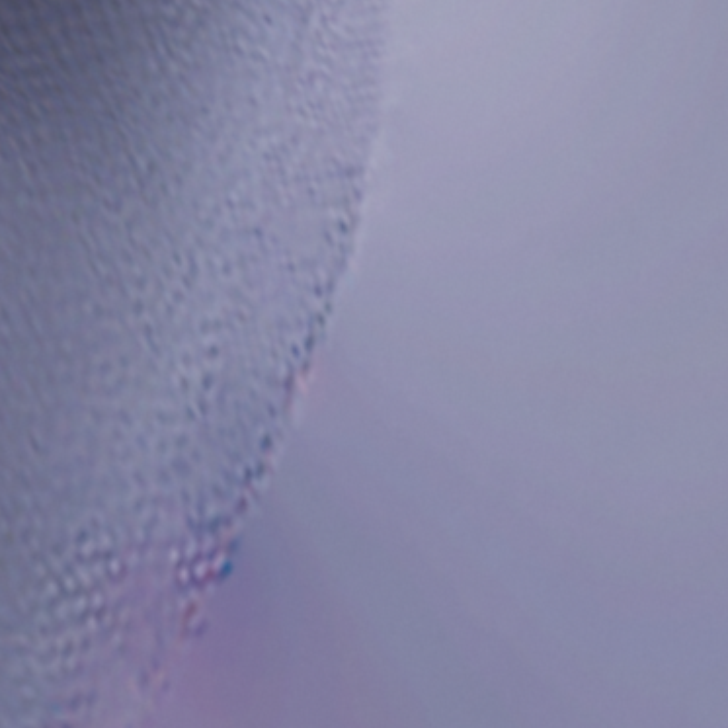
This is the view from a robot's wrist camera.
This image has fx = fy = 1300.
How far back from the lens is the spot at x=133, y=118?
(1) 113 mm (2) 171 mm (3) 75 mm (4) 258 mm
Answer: 2
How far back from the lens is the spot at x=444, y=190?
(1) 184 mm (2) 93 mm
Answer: 1
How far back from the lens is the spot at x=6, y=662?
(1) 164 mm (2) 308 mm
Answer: 1
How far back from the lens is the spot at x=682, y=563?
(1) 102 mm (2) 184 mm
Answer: 2
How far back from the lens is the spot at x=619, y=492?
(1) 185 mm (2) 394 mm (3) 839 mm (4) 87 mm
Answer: 1
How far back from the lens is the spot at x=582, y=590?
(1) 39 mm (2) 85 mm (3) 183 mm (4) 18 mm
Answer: 3
